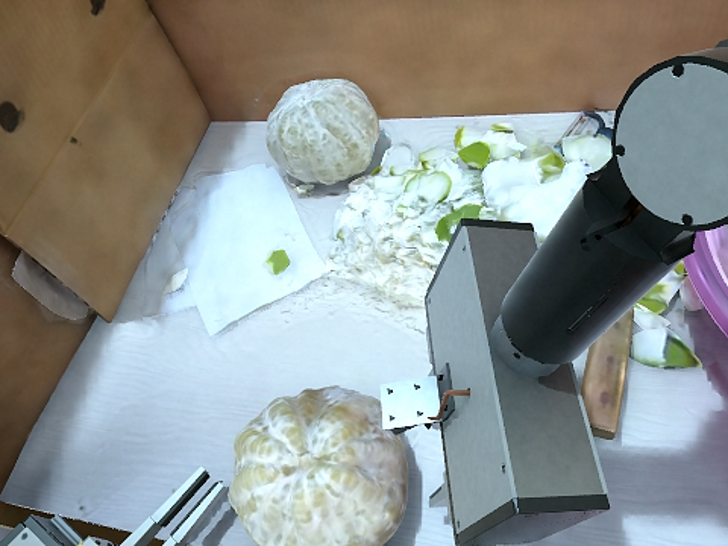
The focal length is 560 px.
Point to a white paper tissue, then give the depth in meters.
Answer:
(260, 214), 0.633 meters

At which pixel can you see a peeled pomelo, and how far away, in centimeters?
(328, 112), 57.4 centimeters

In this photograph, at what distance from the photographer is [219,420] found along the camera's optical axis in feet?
1.657

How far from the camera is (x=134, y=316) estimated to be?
596mm

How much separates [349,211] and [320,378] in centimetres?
18.2

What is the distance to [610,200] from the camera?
0.611 ft

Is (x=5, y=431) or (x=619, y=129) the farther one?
(x=5, y=431)

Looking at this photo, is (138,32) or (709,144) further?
(138,32)

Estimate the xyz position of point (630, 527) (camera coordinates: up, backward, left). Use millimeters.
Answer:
(-177, -379, -185)

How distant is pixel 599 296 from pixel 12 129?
467 mm

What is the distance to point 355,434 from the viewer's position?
38.4cm

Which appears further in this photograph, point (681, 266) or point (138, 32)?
point (138, 32)

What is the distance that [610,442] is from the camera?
16.27 inches

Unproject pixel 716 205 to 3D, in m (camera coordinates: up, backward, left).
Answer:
(0.019, -0.153, -0.100)

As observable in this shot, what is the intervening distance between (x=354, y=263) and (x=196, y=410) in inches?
7.67

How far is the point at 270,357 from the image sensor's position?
1.735ft

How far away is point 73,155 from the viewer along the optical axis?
21.16 inches

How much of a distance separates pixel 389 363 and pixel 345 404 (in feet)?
0.346

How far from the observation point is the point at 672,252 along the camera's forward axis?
17.8 centimetres
